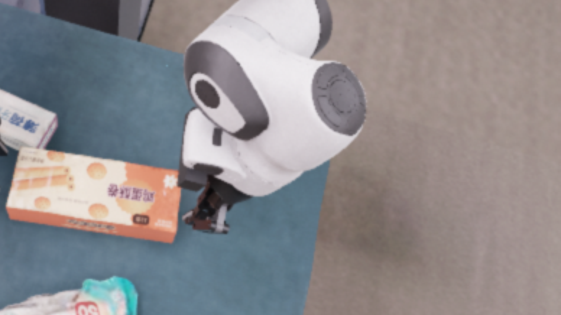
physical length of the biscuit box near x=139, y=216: 22.4 cm
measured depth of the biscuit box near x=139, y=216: 90.4 cm
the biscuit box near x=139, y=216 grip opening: 9.9 cm
